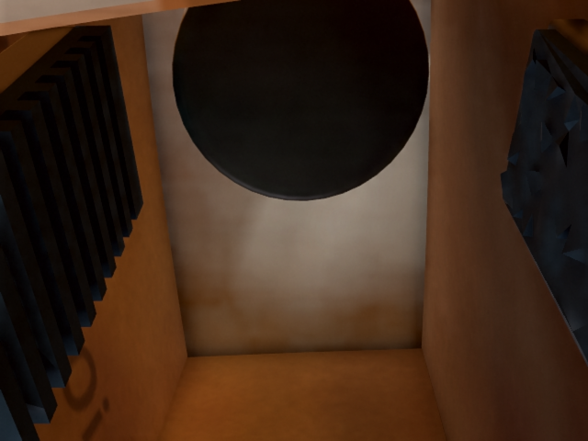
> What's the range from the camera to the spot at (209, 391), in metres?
0.272
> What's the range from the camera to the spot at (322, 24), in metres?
0.071
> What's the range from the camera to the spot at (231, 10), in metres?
0.070
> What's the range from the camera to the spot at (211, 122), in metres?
0.075
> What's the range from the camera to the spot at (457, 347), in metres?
0.232
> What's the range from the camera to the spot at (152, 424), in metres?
0.238
